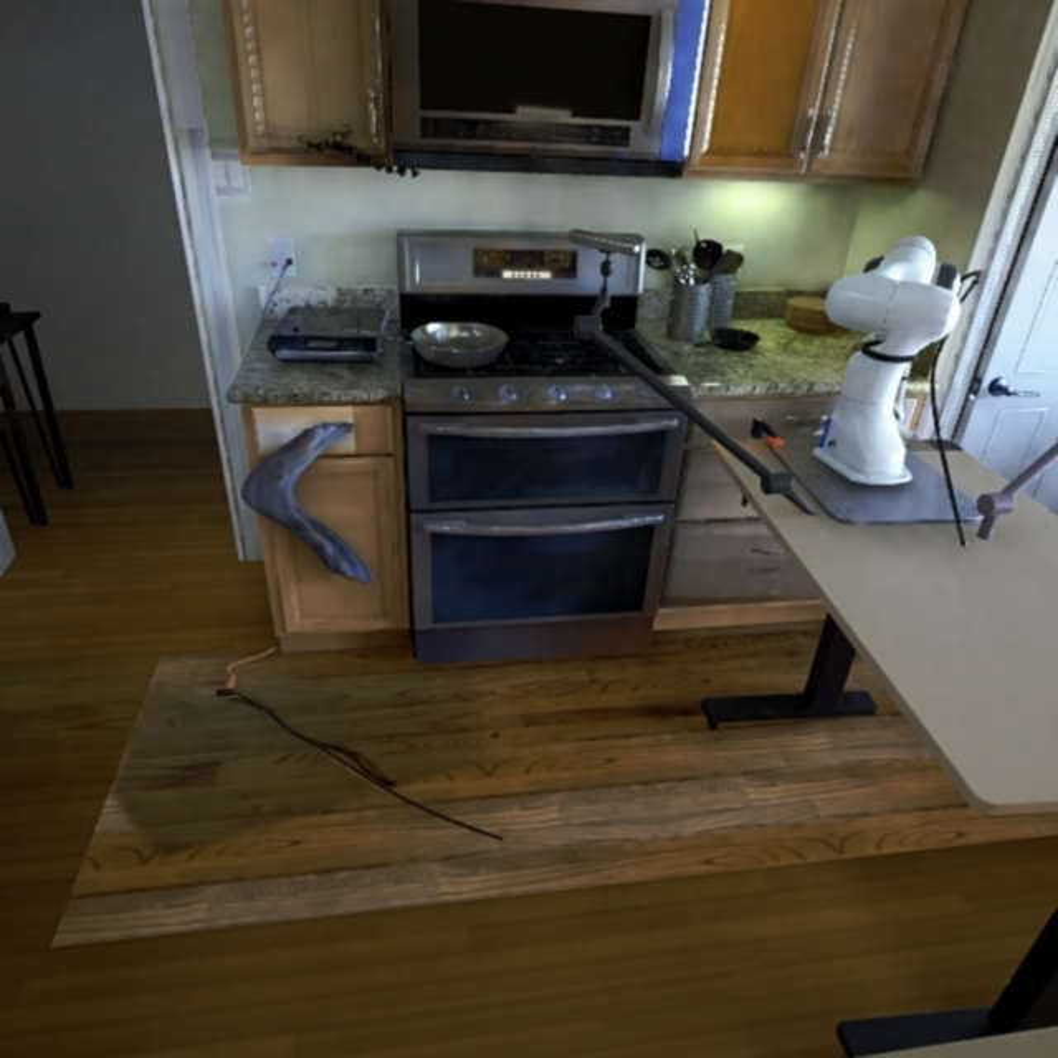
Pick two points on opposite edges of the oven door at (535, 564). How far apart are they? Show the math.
True size ~ 75.5 cm
Endpoints: (411, 569), (665, 560)
Size in the image = sqrt((665 - 411)**2 + (569 - 560)**2) = 254 px
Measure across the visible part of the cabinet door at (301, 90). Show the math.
True size ~ 35.2 cm
Endpoints: (238, 98), (381, 80)
Size in the image = sqrt((381 - 238)**2 + (98 - 80)**2) = 144 px
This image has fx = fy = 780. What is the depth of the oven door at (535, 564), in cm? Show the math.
Depth = focal length * true size / size in the image = 780 * 75.5 / 254 = 231.9 cm
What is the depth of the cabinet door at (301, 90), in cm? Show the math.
Depth = focal length * true size / size in the image = 780 * 35.2 / 144 = 190.7 cm
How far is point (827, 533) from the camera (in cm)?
152.6
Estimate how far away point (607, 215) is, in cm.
250.8
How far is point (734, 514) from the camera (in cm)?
239.6
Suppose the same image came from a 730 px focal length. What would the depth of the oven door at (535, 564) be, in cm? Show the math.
Depth = focal length * true size / size in the image = 730 * 75.5 / 254 = 217.0 cm
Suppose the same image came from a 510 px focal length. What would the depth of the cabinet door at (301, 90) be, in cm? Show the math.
Depth = focal length * true size / size in the image = 510 * 35.2 / 144 = 124.7 cm
